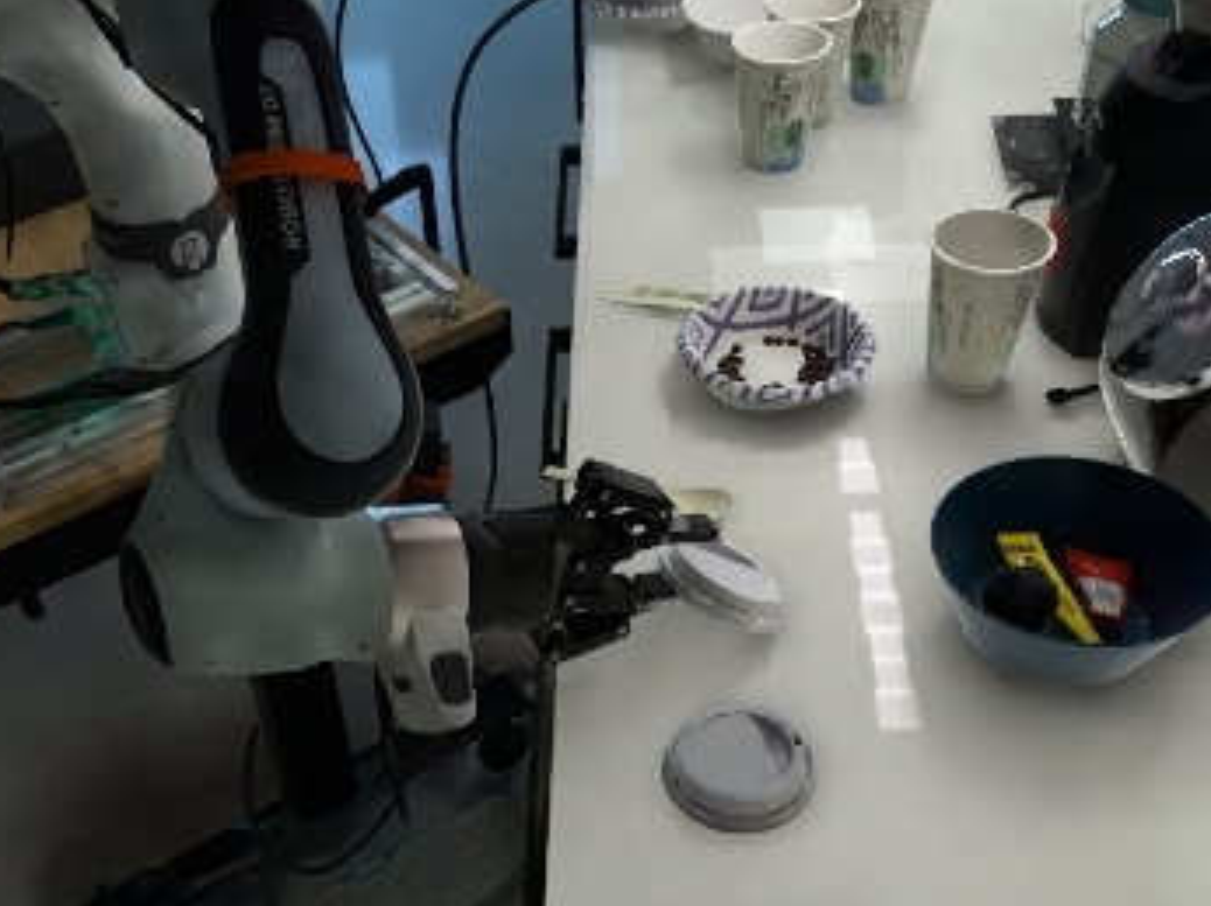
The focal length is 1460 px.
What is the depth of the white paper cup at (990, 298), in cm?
106.5
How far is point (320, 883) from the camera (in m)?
1.915
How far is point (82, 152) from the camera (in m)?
1.208
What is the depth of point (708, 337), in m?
1.165
